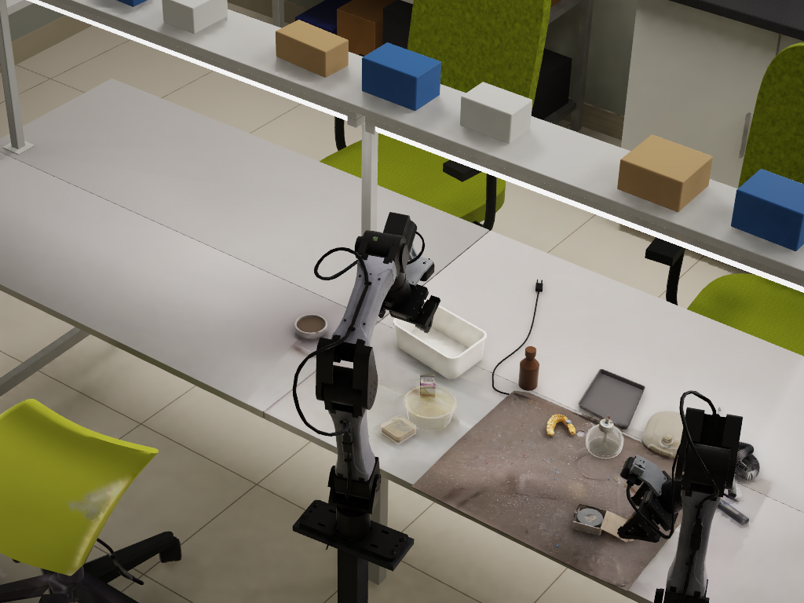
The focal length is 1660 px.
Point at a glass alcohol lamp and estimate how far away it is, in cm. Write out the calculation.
Position in the image: (610, 443)
Endpoints: (585, 439), (623, 444)
Apparent size = √((623 - 585)² + (444 - 439)²) = 38 px
True size ≈ 7.3 cm
Depth = focal length × true size / apparent size = 1660 × 7.3 / 38 = 318.9 cm
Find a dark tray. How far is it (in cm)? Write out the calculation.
Position in the image: (623, 401)
Endpoints: (589, 385), (635, 409)
Apparent size = √((635 - 589)² + (409 - 385)²) = 52 px
True size ≈ 11.0 cm
Depth = focal length × true size / apparent size = 1660 × 11.0 / 52 = 351.2 cm
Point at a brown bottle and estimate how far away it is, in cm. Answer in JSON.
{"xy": [525, 370], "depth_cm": 336.8}
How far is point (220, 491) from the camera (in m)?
4.274
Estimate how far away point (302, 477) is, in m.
4.321
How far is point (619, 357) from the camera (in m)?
3.495
